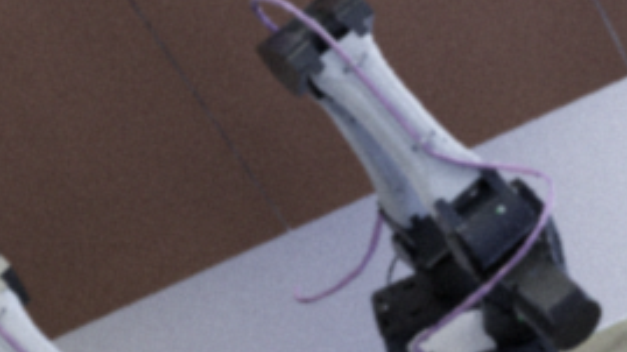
Does the spot at (618, 57) sit beyond the 8 m mark from the camera?
A. No B. Yes
Answer:
A
How far from the spot at (492, 269) is the spot at (439, 339)?
A. 0.01 m B. 0.06 m C. 0.13 m D. 0.03 m
Answer:
C
what is distance of the spot at (85, 215) to the camera
A. 3.86 m B. 5.79 m
Answer:
A
Of the spot at (292, 192) and the spot at (439, 339), which has the smaller depth?
A. the spot at (439, 339) B. the spot at (292, 192)
Answer:
A
